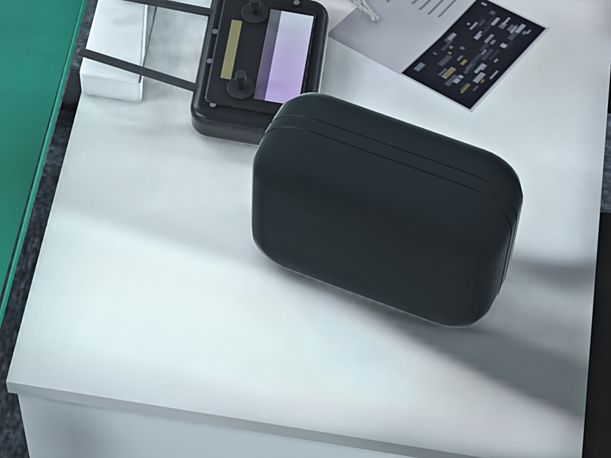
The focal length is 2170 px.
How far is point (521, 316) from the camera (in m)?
2.37
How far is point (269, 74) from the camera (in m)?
2.48
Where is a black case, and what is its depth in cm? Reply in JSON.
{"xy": [429, 223], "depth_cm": 219.5}
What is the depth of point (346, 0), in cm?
260.1
